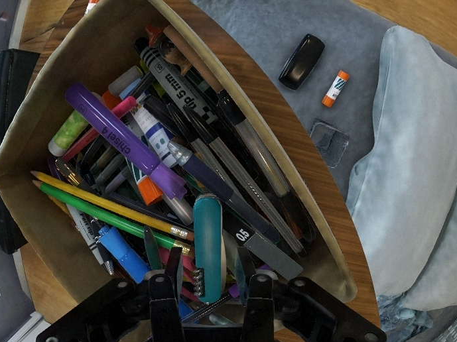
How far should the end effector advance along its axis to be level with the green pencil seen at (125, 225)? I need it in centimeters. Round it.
3 centimetres forward.

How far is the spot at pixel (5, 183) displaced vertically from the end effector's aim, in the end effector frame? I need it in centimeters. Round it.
Estimate: 5 centimetres up.

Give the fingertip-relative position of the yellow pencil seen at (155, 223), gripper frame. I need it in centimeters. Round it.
I'd say 4 centimetres to the left, 1 centimetre up and 3 centimetres forward.

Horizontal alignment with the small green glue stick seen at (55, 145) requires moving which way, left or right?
Left, judging by the image.

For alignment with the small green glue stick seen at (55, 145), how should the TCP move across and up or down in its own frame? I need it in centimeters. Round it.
Aligning the claw with the small green glue stick seen at (55, 145) in the gripper's own frame takes 14 centimetres to the left and 8 centimetres up.

